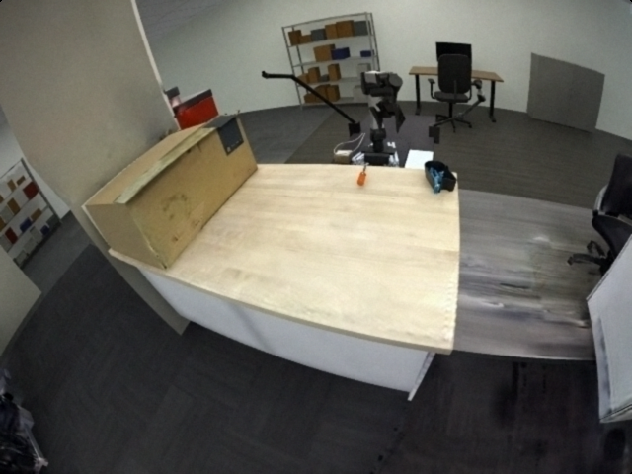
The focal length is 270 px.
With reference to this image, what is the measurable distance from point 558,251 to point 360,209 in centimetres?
186.3

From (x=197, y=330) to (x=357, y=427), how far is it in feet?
4.117

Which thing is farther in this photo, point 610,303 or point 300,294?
point 610,303

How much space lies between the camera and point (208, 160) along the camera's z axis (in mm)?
1092

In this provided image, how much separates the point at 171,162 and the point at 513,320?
1.987 meters

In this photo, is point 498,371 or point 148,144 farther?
point 148,144

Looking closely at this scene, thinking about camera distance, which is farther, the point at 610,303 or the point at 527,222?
the point at 527,222

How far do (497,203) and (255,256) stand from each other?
2.230 metres

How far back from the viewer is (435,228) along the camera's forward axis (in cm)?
85.2

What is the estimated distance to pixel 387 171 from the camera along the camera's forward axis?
1167 mm

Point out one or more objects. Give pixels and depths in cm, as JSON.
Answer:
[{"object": "black container", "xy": [445, 181], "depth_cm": 96.1}, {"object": "brown cardboard box", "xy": [164, 205], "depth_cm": 91.3}]

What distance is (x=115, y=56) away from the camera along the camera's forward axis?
0.951 meters

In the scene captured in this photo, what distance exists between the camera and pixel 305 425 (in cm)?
117.4

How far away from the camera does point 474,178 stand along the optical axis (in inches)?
95.36

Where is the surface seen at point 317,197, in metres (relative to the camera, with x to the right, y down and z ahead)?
(0.006, -0.166, 1.115)

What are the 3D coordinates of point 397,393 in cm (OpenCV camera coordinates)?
(42.6, 81.8, 121.1)

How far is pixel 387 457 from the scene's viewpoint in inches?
38.13

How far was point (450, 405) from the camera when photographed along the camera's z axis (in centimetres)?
108.5
